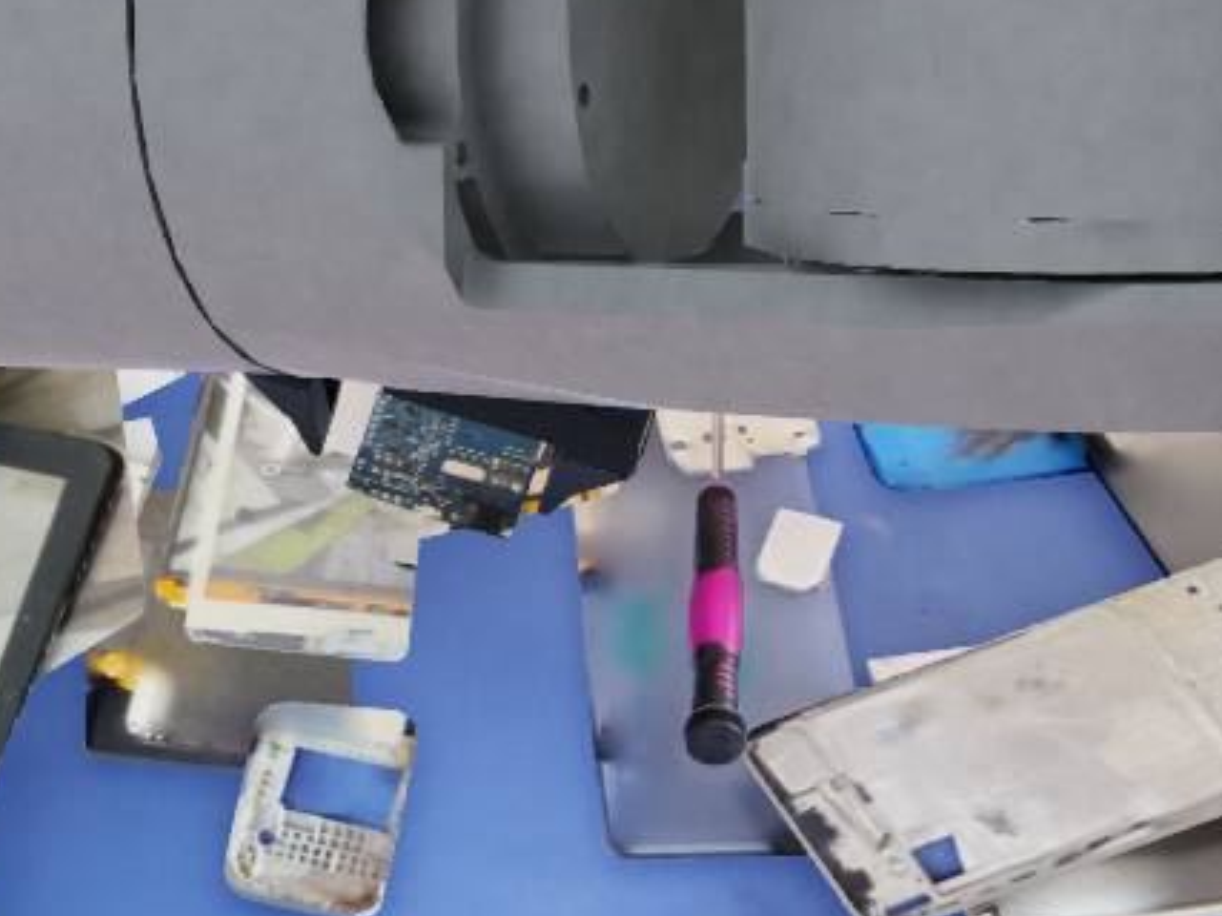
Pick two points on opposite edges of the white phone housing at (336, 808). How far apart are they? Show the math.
Physical span ≈ 4.4 cm
Endpoints: (240, 787), (400, 822)
Span in pixels = sqrt((400 - 240)^2 + (822 - 787)^2) = 164 px
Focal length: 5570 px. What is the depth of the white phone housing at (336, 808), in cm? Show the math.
Distance from the camera = focal length * physical span / span in pixels = 5570 * 4.4 / 164 = 149.4 cm
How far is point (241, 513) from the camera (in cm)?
153.5
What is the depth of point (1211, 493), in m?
1.592
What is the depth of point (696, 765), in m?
1.521
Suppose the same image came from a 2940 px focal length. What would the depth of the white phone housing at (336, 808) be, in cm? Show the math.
Distance from the camera = focal length * physical span / span in pixels = 2940 * 4.4 / 164 = 78.9 cm
